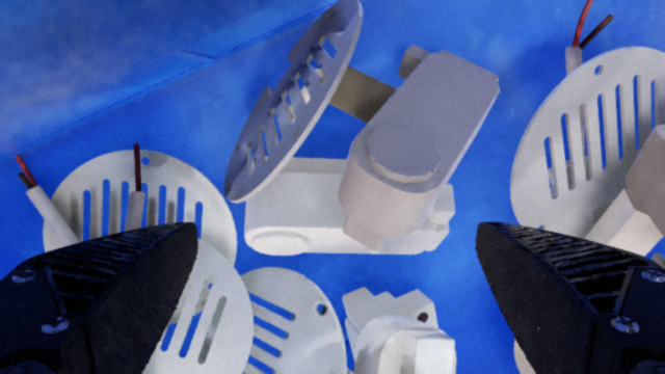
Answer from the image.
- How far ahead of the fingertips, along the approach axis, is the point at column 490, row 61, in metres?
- 0.039 metres
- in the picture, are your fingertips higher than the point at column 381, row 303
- yes
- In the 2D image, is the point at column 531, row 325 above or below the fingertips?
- below
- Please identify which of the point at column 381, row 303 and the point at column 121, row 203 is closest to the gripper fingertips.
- the point at column 381, row 303
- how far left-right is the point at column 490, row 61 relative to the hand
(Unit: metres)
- 0.060 metres right
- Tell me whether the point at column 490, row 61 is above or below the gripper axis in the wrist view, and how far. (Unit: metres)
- 0.049 metres up
